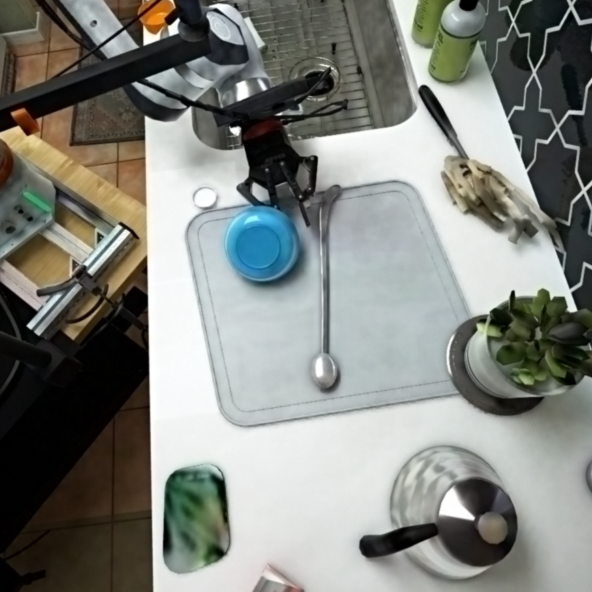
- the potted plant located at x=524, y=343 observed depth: 20.6 inches
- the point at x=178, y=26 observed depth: 18.4 inches
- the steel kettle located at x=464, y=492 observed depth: 19.7 inches
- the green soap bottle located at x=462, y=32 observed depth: 29.0 inches
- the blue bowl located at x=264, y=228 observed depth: 26.0 inches
